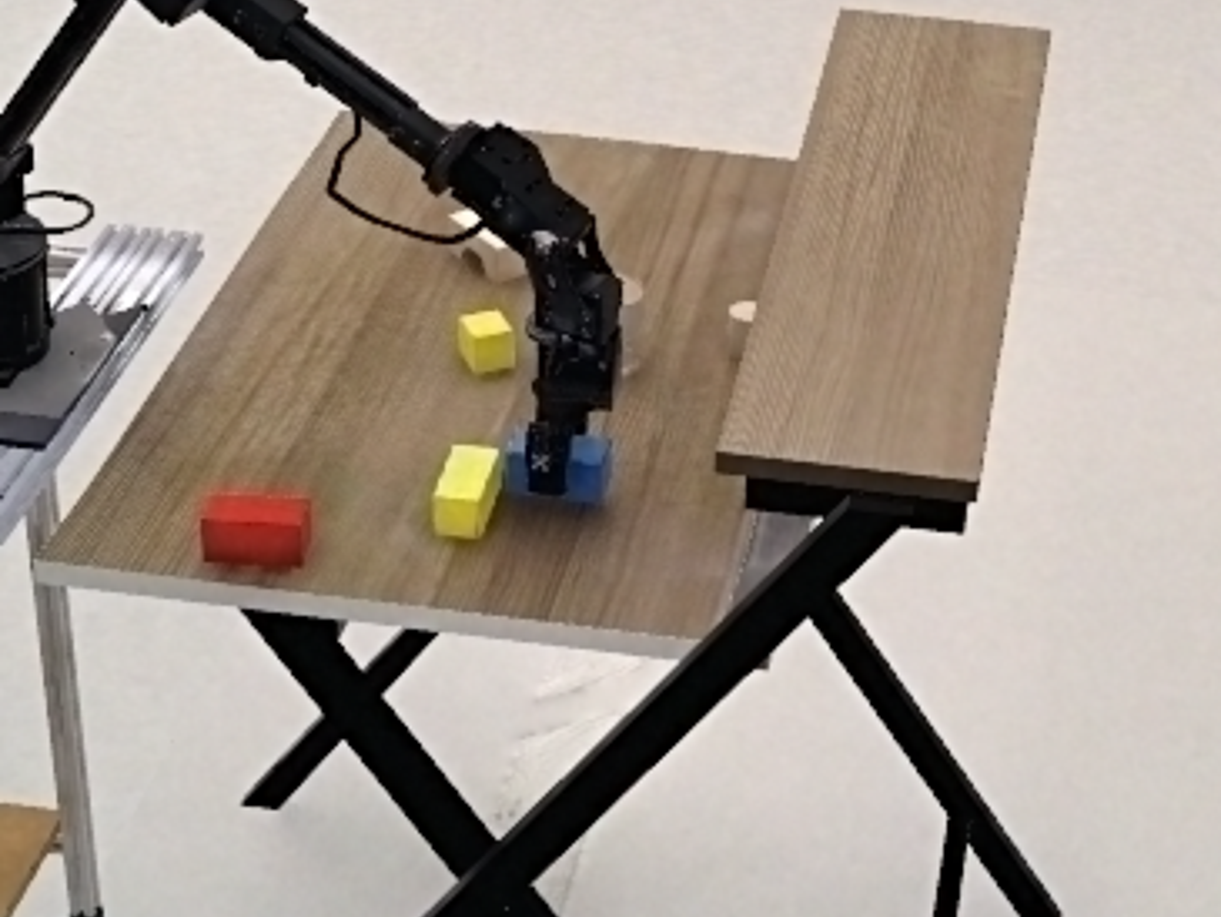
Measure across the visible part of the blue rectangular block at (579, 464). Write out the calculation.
Physical span ~ 4.1 cm
Edges: (575, 501), (583, 435)
Span in pixels = sqrt((583 - 575)**2 + (501 - 435)**2) = 66 px
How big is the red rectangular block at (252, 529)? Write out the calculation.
Physical span ~ 6.4 cm
Edges: (200, 527), (311, 533)
Span in pixels = sqrt((311 - 200)**2 + (533 - 527)**2) = 111 px
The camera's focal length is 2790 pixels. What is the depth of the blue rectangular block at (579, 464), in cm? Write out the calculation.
Distance from the camera = focal length * physical span / span in pixels = 2790 * 4.1 / 66 = 173.3 cm
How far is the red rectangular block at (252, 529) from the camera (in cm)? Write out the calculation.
Distance from the camera = focal length * physical span / span in pixels = 2790 * 6.4 / 111 = 160.9 cm
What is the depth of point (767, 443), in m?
1.563
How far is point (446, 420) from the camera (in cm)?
181.0
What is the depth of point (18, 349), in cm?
179.6
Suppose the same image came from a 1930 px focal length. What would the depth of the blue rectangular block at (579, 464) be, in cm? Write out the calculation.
Distance from the camera = focal length * physical span / span in pixels = 1930 * 4.1 / 66 = 119.9 cm
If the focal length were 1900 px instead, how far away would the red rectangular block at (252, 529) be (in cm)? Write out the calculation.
Distance from the camera = focal length * physical span / span in pixels = 1900 * 6.4 / 111 = 109.5 cm
